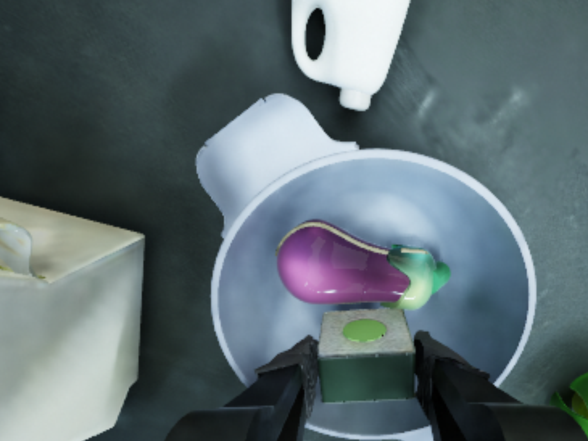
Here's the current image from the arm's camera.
> I need to know: is the purple eggplant at pixel column 340, row 271 nearer the camera than the dark green block at pixel column 387, row 367 is? Return a boolean.
false
> Depth estimate for the spot at pixel column 471, row 398, please.
I'd say 8.4cm.
> Depth to the spot at pixel column 297, row 107, please.
11.2cm.
> Is the spot at pixel column 21, row 354 at less than 6cm from the camera? Return a boolean.
false
> How far is the spot at pixel column 41, row 379 from where the picture was taken?
Looks like 13.8cm.
> What's the depth of the spot at pixel column 511, row 211 in this frame?
16.1cm from the camera.
> camera to the spot at pixel column 152, row 5 distance pls
17.2cm, roughly.
> Would the spot at pixel column 413, row 76 be more than 9cm from the camera in this shot? Return a boolean.
true
